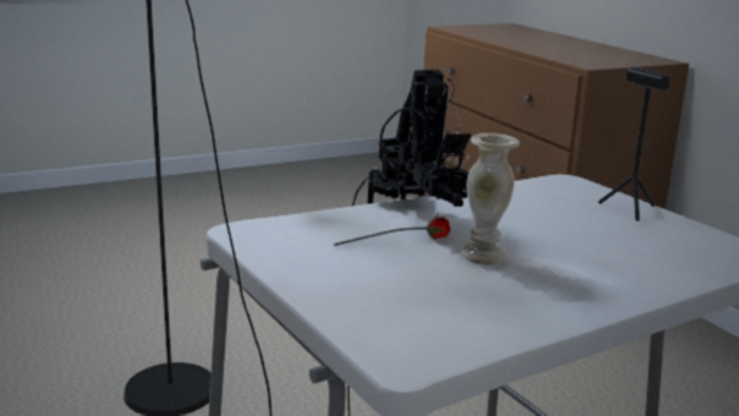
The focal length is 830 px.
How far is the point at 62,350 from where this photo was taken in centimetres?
253.4

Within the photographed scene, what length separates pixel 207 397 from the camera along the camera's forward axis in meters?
2.291

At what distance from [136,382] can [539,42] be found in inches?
73.66

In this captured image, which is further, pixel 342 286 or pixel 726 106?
pixel 726 106

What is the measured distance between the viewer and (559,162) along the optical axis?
8.994 ft

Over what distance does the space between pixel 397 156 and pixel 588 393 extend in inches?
47.56

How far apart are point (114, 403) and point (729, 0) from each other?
2.232 m

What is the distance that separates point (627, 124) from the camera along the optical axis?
273.8 cm

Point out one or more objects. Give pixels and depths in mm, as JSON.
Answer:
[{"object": "red rose", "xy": [435, 231], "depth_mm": 1397}, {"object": "marble vase", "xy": [484, 205], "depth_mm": 1283}]

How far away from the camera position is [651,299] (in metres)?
1.220

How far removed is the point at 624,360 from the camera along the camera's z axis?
8.501ft

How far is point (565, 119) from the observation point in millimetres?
2688

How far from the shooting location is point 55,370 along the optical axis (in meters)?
2.426

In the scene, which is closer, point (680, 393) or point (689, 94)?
point (680, 393)

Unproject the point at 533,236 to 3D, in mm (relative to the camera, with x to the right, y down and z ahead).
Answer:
(286, 49, 1443)

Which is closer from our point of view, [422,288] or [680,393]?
[422,288]

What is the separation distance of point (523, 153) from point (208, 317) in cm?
122.5

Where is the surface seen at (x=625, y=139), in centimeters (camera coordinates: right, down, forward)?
(85.5, -22.9, 275.6)
